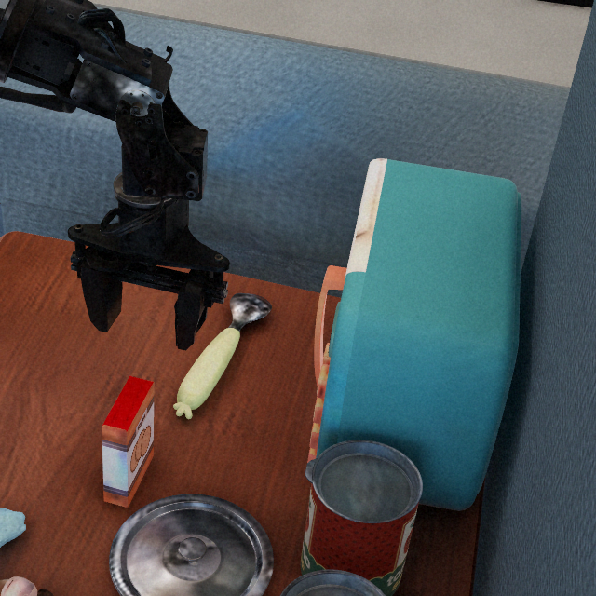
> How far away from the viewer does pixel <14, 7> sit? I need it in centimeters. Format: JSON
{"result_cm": 60.5}
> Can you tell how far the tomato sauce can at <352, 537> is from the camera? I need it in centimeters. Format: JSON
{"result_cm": 66.8}
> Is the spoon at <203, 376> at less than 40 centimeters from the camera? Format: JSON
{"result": false}
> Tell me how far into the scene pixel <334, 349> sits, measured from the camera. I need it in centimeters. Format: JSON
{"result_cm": 69.3}
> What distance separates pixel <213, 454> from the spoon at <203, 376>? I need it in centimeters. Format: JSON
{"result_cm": 6.2}
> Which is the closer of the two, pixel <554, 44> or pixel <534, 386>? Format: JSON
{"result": "pixel <534, 386>"}
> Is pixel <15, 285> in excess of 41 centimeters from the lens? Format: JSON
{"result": true}
